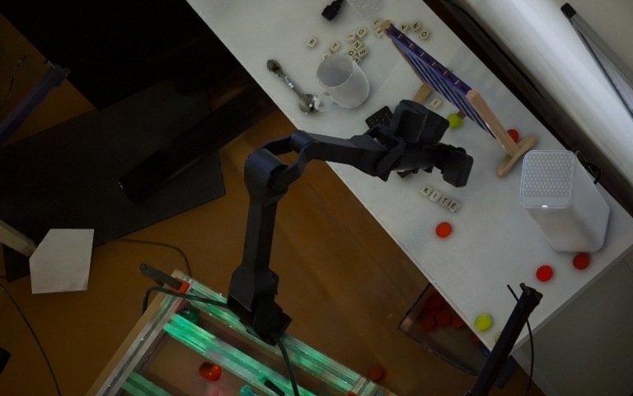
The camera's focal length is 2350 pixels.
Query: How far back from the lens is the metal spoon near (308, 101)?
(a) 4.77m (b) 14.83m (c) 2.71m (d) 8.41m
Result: a
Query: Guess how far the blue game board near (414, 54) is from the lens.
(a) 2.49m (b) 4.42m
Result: b
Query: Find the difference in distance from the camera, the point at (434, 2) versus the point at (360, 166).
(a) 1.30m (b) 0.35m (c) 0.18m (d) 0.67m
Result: a
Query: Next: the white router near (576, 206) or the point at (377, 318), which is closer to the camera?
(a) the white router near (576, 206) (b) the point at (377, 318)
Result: a
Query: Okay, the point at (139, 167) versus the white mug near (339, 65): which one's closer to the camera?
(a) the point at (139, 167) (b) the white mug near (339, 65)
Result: b
